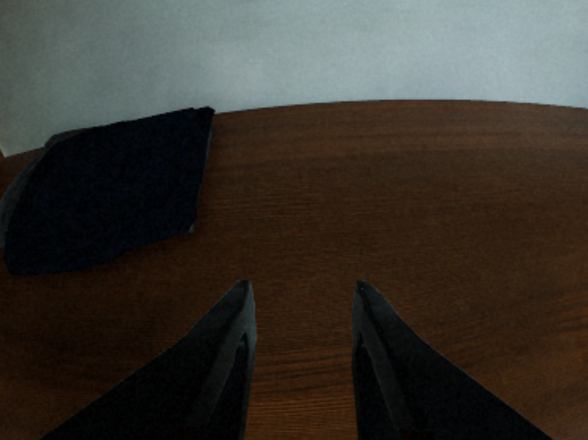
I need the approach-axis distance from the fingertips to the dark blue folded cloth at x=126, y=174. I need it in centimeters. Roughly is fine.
About 28 cm along the axis.
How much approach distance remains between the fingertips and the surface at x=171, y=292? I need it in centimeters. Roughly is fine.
About 13 cm.
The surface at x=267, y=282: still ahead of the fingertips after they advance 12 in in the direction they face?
no
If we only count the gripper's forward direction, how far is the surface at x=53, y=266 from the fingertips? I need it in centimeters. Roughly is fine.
15 cm more.
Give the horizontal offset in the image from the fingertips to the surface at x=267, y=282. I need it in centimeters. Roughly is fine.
3 cm to the left or so.
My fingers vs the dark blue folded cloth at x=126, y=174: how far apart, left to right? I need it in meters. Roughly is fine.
Maybe 0.21 m to the left.
